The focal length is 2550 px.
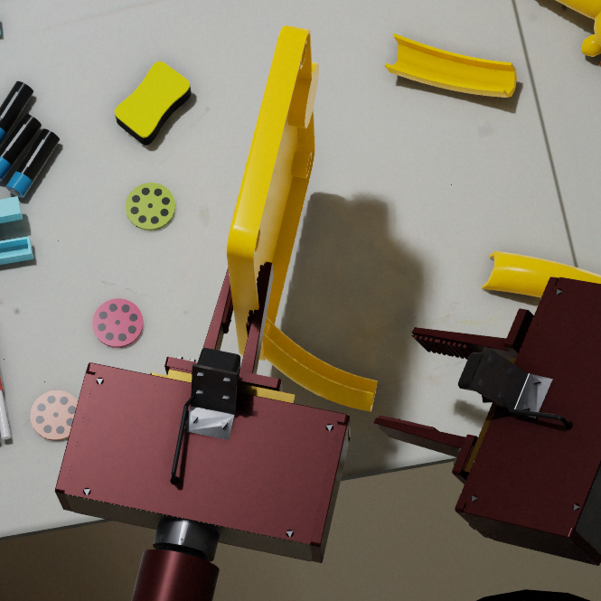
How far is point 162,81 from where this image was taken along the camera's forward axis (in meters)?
1.748

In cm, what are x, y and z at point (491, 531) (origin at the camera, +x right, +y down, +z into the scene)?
(11.5, 13.9, 153.8)

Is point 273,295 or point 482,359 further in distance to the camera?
point 273,295

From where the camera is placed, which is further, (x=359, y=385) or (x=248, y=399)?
(x=359, y=385)

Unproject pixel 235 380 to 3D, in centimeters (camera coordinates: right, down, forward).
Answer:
(-3.8, 4.7, 149.9)

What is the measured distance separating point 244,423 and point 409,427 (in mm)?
121

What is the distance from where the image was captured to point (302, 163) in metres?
1.676

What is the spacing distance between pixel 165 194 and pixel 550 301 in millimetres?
307

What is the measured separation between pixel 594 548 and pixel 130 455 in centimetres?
27.9

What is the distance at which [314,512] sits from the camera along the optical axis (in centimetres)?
150.1

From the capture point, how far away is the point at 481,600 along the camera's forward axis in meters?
1.972

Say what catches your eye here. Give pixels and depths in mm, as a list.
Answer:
- pink slide disc (119,322): 1704 mm
- yellow drawing board (289,144): 1642 mm
- yellow leg (316,372): 1653 mm

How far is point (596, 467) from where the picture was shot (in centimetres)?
149.1

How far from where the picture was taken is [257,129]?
1.504 metres

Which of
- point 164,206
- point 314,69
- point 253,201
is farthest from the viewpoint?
point 164,206

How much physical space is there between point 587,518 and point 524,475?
4.8 cm

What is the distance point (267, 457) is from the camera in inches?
59.56

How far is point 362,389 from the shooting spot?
65.03 inches
